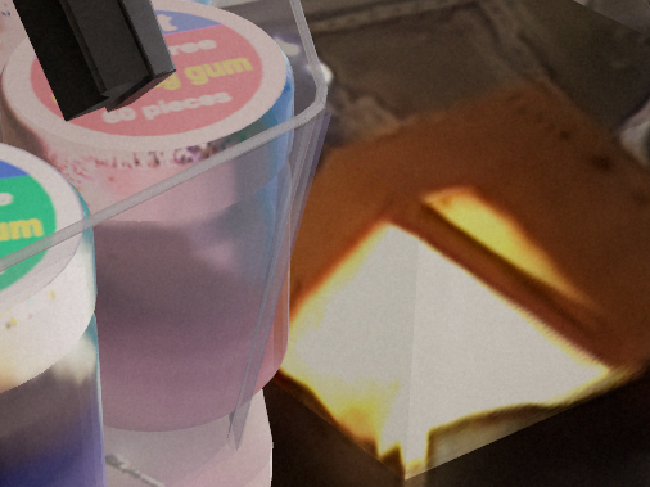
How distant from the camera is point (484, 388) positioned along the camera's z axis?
1758 mm

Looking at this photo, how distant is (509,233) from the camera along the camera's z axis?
1.665 metres

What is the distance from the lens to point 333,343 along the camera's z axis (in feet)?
5.781

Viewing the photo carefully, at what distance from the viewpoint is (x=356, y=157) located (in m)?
1.639

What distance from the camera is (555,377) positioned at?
5.923 ft

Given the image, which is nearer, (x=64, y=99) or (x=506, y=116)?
(x=64, y=99)

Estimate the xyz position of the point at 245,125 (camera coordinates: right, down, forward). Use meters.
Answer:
(-0.013, -0.020, 0.348)

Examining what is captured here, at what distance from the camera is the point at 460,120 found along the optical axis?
5.522 feet

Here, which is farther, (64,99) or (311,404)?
(311,404)

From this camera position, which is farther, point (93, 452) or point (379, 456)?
point (379, 456)

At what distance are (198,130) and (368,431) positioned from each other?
56.82 inches

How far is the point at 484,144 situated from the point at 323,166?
0.429ft

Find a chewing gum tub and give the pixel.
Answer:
(23, 436)

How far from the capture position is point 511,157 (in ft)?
5.389

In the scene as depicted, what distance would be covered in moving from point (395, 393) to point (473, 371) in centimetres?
7.0

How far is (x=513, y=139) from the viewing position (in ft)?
5.455

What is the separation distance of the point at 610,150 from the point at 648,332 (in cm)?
23.3

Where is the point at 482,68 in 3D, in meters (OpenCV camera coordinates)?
(0.132, -0.147, 1.745)
